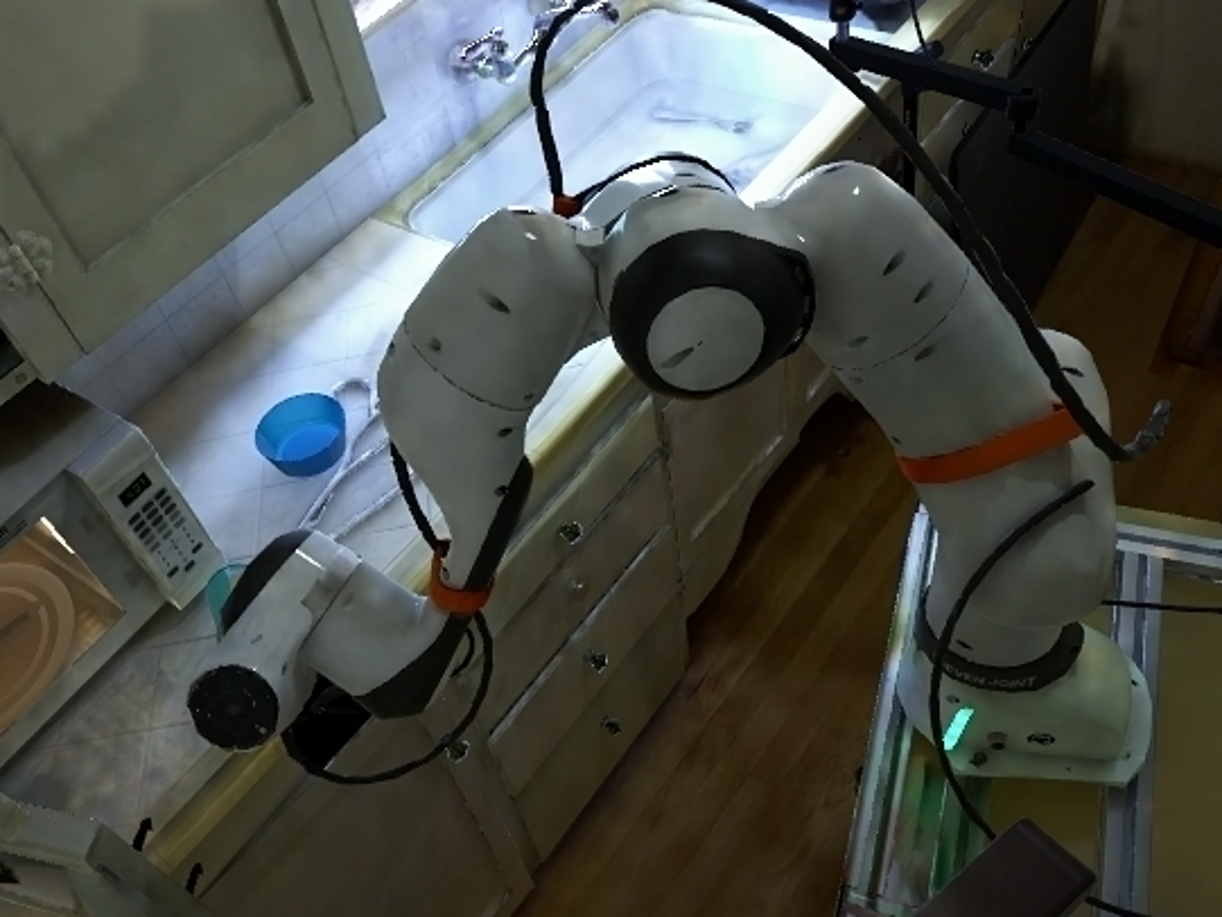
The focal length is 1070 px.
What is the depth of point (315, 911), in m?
1.36
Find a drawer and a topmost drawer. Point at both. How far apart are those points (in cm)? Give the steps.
Drawer: at (552, 789), depth ≈ 177.9 cm
Topmost drawer: at (624, 446), depth ≈ 147.7 cm
Gap across the image ≈ 56.4 cm
Depth gap = 177.9 − 147.7 = 30.2 cm
Straight-line distance = √(gap across the image² + depth gap²) = √(56.4² + 30.2²) = 64.0 cm
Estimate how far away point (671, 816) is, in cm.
191.5
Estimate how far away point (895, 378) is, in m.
0.69
